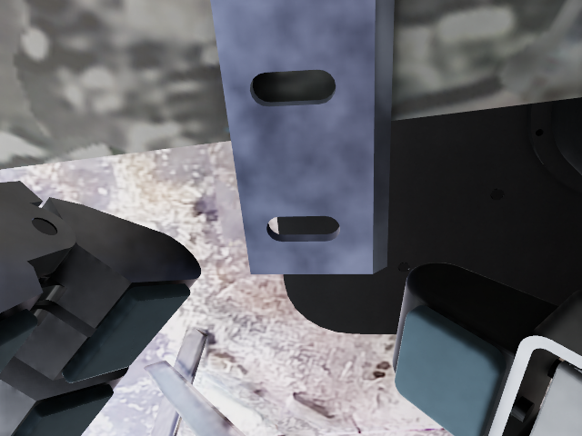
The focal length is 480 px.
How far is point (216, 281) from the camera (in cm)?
107.2
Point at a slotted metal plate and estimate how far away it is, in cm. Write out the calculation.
Pixel: (331, 175)
Endpoints: (230, 137), (390, 137)
Span in the image = 390 - 230 = 160 px
Physical span ≈ 3.3 cm
Depth = focal length * physical span / span in the image = 480 * 3.3 / 160 = 9.9 cm
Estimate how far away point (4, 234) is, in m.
0.07
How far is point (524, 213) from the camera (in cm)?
48.2
